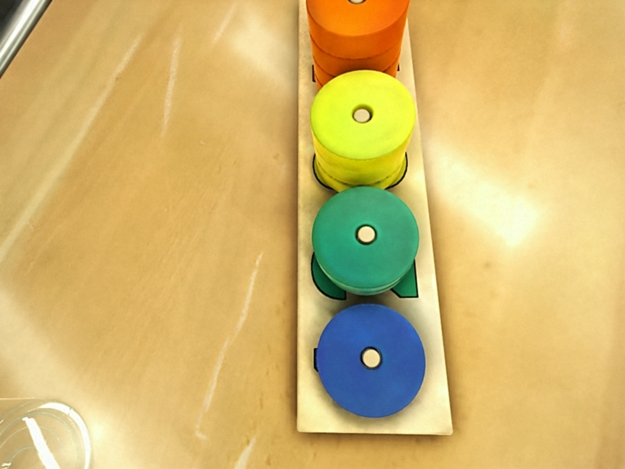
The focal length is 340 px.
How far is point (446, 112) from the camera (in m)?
0.16
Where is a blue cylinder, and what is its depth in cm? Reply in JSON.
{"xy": [353, 325], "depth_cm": 12.0}
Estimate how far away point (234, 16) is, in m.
0.20
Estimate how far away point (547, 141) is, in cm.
15.4
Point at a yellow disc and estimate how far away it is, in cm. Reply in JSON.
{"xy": [331, 102], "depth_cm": 12.2}
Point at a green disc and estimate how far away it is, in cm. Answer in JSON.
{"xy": [363, 201], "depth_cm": 12.1}
